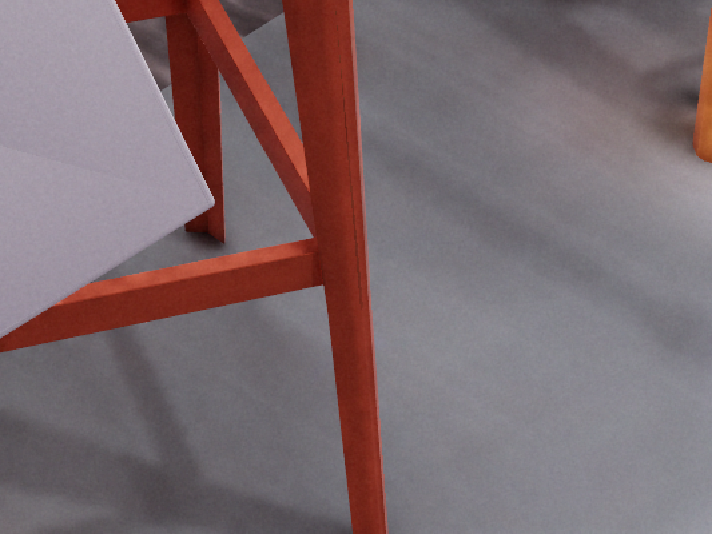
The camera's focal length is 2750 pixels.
the surface at <579, 63> z distance from camera (feet): 6.7
distance camera to the surface at <441, 24> (feet): 6.8
the surface at <246, 290> z distance from camera (feet): 4.9
depth to the surface at <552, 46> (feet): 6.7
the surface at <202, 38> distance to camera (feet): 5.5
the surface at <547, 163> minus the surface at <461, 533> depth (feet): 0.9
